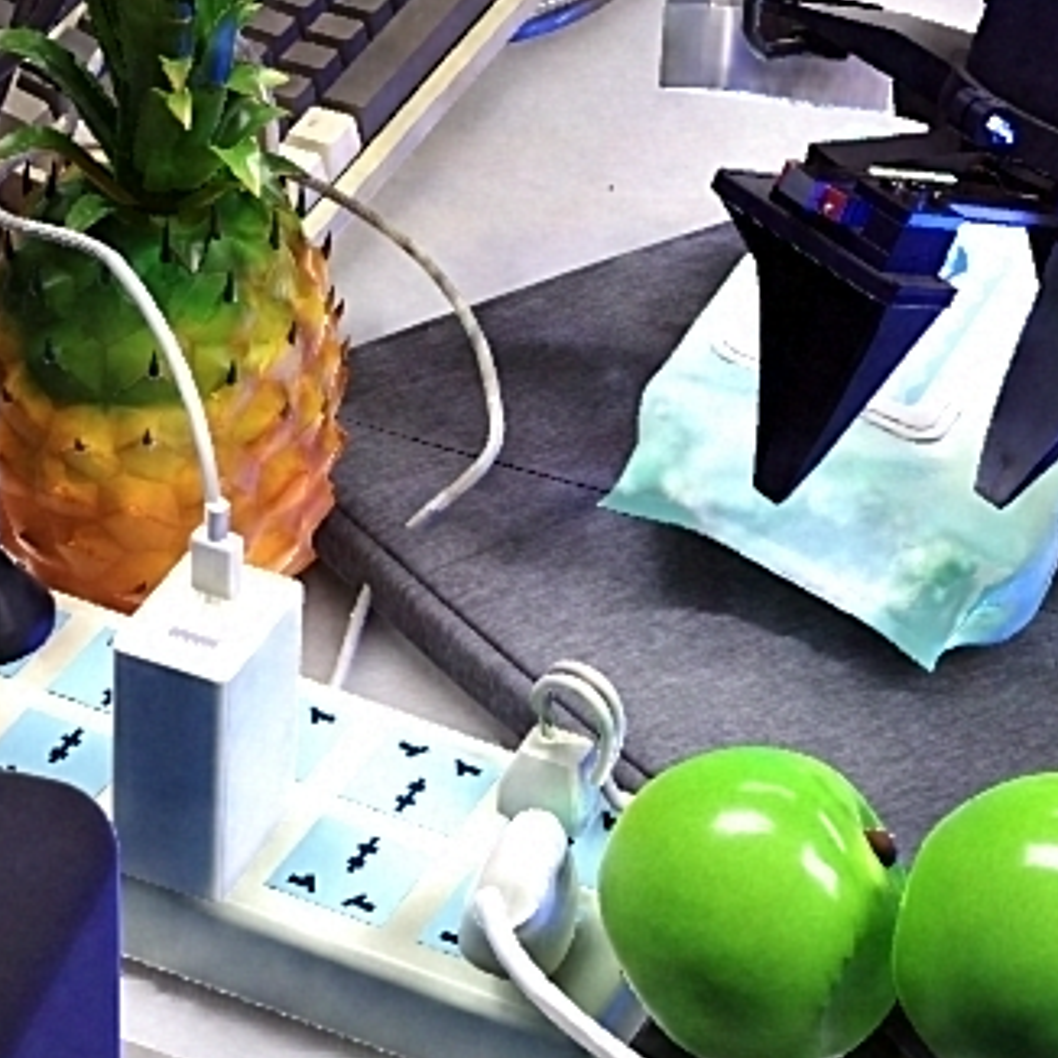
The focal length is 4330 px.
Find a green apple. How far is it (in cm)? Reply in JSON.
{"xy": [744, 926], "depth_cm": 99.3}
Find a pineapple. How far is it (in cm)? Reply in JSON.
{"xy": [215, 209], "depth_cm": 110.3}
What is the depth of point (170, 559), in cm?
113.3
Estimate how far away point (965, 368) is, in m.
1.218
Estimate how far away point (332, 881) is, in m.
1.060
